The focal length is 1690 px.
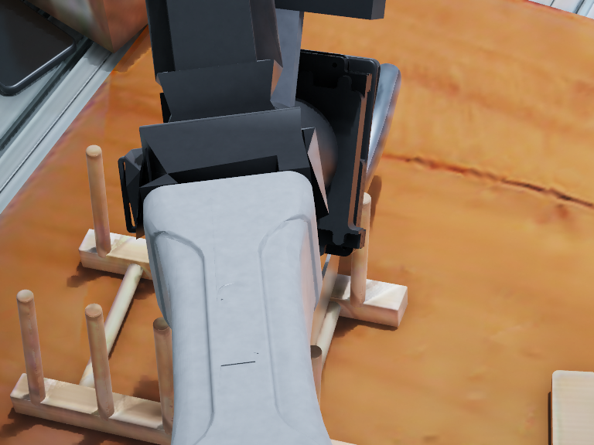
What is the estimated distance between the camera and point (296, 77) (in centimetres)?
80.8

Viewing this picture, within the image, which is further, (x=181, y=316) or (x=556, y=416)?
(x=556, y=416)

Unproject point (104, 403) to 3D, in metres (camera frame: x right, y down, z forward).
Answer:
(-0.112, 0.106, 0.984)

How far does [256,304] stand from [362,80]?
0.27 m

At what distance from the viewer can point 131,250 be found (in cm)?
107.5

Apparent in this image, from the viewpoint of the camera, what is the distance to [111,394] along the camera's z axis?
98.3 cm

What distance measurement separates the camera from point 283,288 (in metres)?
0.59

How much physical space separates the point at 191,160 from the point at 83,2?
0.57 meters

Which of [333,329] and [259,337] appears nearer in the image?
[259,337]

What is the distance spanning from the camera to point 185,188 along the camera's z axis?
0.64m

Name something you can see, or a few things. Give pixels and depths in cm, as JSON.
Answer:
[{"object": "wooden dish rack", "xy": [121, 255], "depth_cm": 107.3}]

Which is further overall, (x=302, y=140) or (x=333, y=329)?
(x=333, y=329)

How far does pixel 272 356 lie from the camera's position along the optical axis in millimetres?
563

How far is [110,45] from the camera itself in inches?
47.99

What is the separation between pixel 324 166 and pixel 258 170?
15.2 cm

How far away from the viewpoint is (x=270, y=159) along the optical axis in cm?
66.1

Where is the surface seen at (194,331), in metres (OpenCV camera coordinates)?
(-0.035, 0.037, 0.577)

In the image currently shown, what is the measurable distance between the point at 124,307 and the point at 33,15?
293mm
